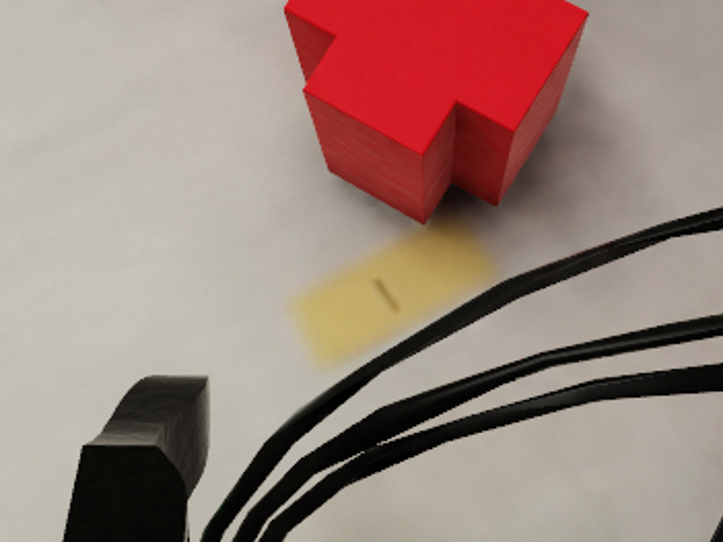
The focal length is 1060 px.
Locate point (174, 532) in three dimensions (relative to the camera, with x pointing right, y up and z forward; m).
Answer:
(-0.017, -0.024, 0.094)

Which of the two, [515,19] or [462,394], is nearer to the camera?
[462,394]

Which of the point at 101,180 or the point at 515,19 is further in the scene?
the point at 101,180

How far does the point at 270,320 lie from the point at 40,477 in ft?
0.171

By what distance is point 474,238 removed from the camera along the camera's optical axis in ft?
0.638

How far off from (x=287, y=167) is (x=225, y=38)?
0.029 meters

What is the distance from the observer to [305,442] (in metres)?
0.189

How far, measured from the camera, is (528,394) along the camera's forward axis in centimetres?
18.8

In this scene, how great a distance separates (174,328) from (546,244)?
6.9 centimetres

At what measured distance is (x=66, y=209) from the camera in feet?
0.658

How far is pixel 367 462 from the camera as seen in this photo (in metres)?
0.068

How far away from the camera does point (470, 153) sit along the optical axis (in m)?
0.174

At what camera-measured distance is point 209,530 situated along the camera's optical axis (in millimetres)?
76

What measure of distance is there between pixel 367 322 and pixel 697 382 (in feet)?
0.431

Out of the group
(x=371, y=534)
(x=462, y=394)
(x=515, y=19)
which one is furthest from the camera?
(x=371, y=534)

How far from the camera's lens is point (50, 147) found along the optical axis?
20.3 cm

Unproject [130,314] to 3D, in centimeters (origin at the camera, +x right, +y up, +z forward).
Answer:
(-4.3, -0.8, 19.6)

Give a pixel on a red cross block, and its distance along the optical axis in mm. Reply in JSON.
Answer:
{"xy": [410, 87], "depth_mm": 156}
